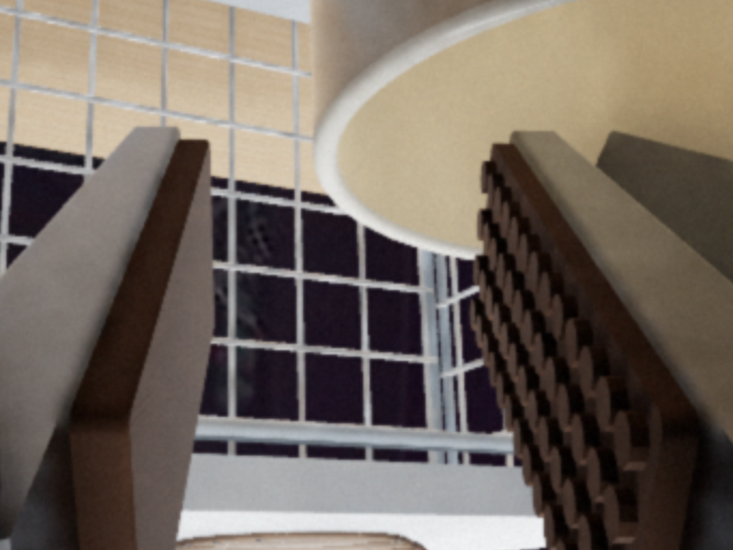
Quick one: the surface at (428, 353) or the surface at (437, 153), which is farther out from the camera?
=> the surface at (428, 353)
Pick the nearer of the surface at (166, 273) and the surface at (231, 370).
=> the surface at (166, 273)
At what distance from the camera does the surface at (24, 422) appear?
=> 5 centimetres
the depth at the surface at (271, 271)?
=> 36 centimetres
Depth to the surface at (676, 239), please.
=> 8 centimetres
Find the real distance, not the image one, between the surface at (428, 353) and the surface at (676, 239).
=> 30 centimetres
